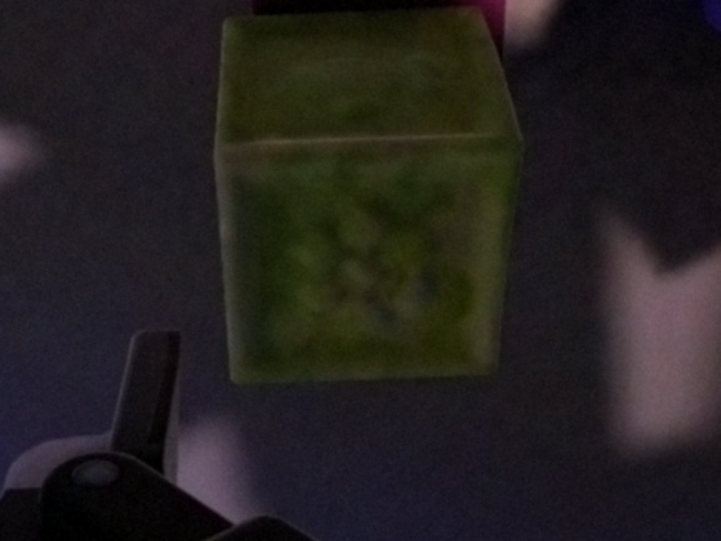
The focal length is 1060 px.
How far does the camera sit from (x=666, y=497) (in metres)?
0.409

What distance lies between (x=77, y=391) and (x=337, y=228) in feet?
0.613

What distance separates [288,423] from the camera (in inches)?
14.45

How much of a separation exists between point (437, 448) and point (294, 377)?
18.1cm

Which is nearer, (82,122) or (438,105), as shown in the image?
(438,105)

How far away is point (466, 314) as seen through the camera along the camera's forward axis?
20.8 cm

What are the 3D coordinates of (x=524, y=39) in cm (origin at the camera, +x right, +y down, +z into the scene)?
(4.4, -6.3, 29.2)

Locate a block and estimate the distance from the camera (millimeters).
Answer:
(351, 166), 183 millimeters

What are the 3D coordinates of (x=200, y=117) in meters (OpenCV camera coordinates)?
(-0.045, -0.043, 0.294)

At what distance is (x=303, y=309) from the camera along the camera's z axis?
0.203 m

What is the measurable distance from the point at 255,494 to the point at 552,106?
0.177 m

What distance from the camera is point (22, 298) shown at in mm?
323

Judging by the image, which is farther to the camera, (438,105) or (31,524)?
(438,105)

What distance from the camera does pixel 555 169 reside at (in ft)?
1.044

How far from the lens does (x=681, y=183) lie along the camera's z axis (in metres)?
0.326

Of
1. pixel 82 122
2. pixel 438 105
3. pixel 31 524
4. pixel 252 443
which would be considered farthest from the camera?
pixel 252 443

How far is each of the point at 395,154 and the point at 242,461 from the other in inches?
8.58

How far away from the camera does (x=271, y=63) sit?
207 mm
